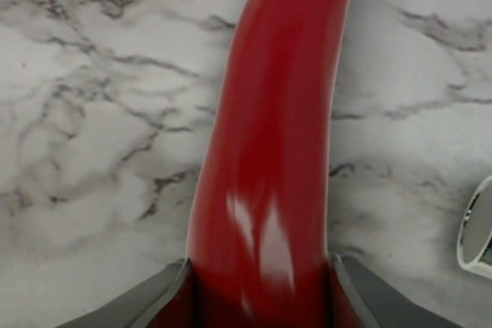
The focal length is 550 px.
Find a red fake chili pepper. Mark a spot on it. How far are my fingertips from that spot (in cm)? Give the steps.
Where the fingertips would meet: pixel (261, 256), depth ≈ 10.7 cm
Red fake chili pepper: pixel (282, 251), depth ≈ 9.7 cm
Forward = object depth − fingertip depth = 9.7 − 10.7 = -1.0 cm
Right of the fingertips ≈ 0.4 cm
Down from the fingertips ≈ -0.2 cm
Distance = √(forward² + right² + down²) = √((-1.0)² + 0.4² + (-0.2)²) = 1.1 cm
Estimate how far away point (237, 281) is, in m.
0.097
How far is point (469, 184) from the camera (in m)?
0.132
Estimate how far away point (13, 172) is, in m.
0.132
